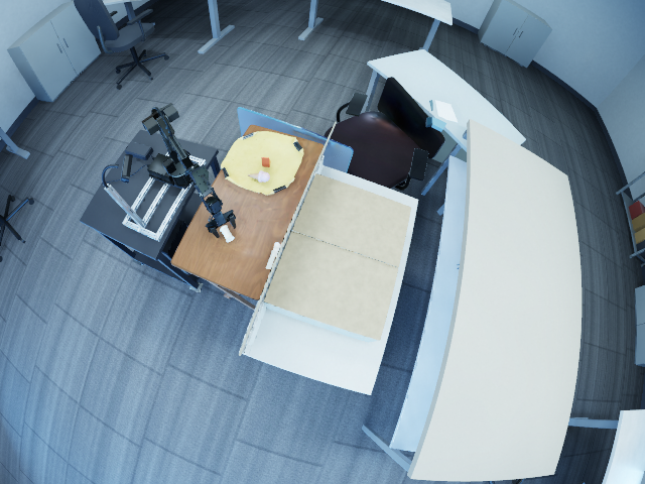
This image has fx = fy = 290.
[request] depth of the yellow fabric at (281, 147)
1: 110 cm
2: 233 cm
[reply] 1
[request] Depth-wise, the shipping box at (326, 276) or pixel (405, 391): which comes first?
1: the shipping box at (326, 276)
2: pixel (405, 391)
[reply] 1
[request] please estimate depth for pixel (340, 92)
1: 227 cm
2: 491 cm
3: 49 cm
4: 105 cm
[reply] 1
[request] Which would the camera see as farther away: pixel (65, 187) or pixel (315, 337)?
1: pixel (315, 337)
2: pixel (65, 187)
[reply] 2
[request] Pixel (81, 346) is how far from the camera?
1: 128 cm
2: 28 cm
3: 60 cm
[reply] 1
